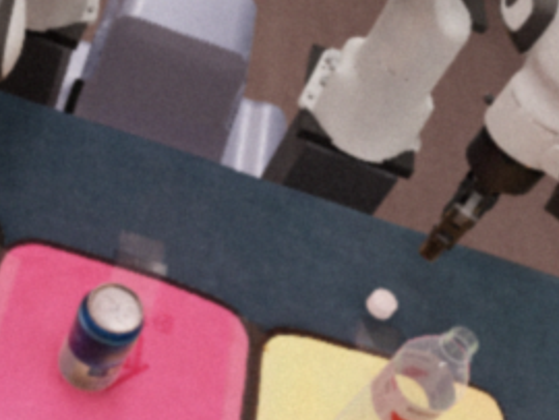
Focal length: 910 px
Depth reading at the spot at pixel (328, 121)?
1. 2439 mm 2. 1287 mm
2
How far is the clear water bottle at pixel (377, 412) from where the picture was taken?
1. 904 mm 2. 612 mm
1
How far away does the blue drink can at pixel (106, 309) sit from the point where this was shot?
1. 575 mm 2. 848 mm
2
Are the camera and the spot at pixel (40, 243) separated by more than 500 mm?
1. No 2. Yes
2
Estimate the distance between the camera and the spot at pixel (421, 118).
1. 2113 mm 2. 788 mm 3. 1290 mm
3
Looking at this photo, what's the depth of the spot at pixel (185, 5)?
1. 2299 mm 2. 6861 mm 3. 3972 mm 4. 1331 mm
4
Estimate the camera's range to the spot at pixel (352, 369).
1. 3573 mm 2. 1065 mm 3. 581 mm 4. 1951 mm
2
Compute the depth of the spot at pixel (131, 247) in camera coordinates.
1. 2234 mm 2. 10147 mm 3. 4761 mm 4. 1048 mm
4
